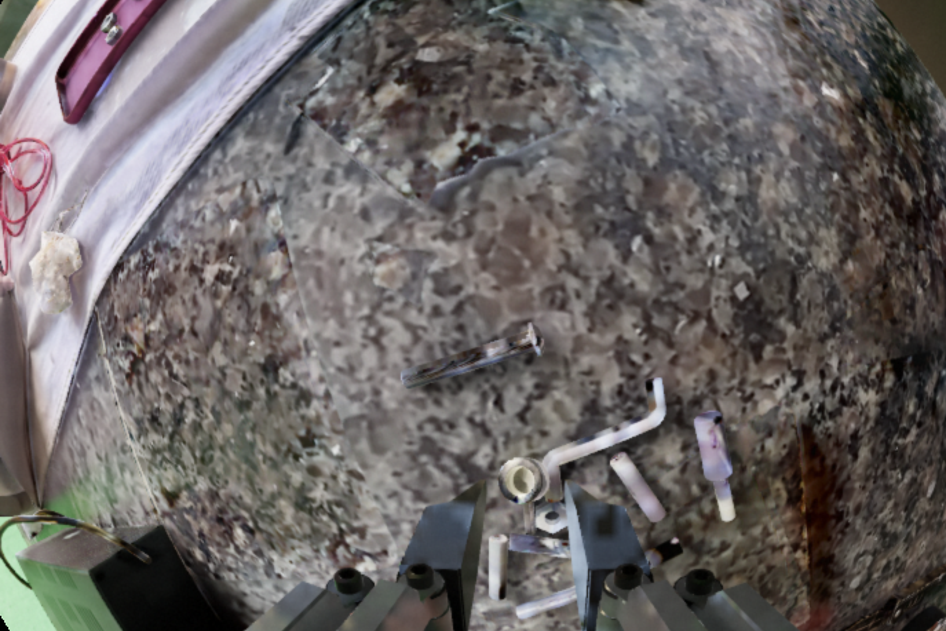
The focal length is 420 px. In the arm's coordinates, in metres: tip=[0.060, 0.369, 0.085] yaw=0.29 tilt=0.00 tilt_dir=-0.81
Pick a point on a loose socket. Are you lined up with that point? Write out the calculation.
Loose socket: pixel (519, 480)
Where the gripper would land: (526, 480)
Gap right in the image: about -0.003 m
Gap up in the image: about 0.000 m
Image right, in the arm's axes = (cos(yaw), sin(yaw)) = (cos(0.29), sin(0.29)) = (0.958, 0.286)
Image up, in the arm's axes = (-sin(yaw), cos(yaw)) = (-0.286, 0.958)
Move = gap right * image right + gap up * image up = -0.003 * (0.958, 0.286) + 0.000 * (-0.286, 0.958) = (-0.003, -0.001) m
New position = tip + move = (0.060, 0.369) + (-0.003, -0.001) = (0.057, 0.368) m
Distance to move = sqrt((-0.003)^2 + (-0.001)^2) = 0.003 m
Lined up (within 0.02 m)? 0.003 < 0.02, so yes
